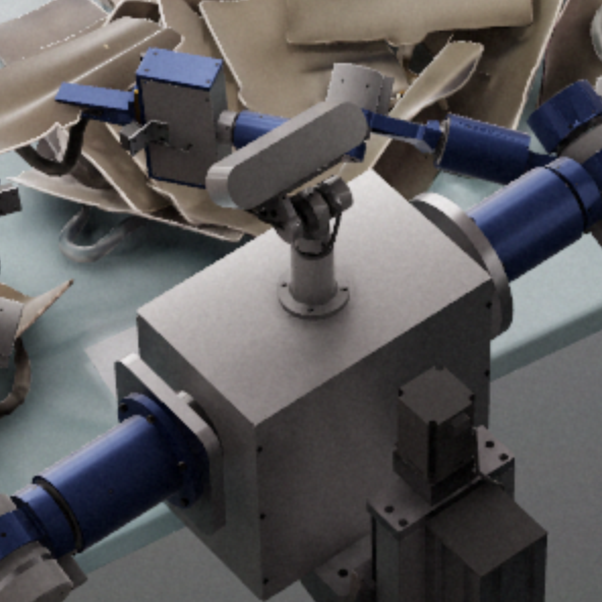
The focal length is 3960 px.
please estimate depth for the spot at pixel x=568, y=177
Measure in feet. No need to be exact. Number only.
13

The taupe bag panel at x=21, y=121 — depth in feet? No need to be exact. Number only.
14

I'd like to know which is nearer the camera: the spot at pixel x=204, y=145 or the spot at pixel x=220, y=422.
spot at pixel x=220, y=422

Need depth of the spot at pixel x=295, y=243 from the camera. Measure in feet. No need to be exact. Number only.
12

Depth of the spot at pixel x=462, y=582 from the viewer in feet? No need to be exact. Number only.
12

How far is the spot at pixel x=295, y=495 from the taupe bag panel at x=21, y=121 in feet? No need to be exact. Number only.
2

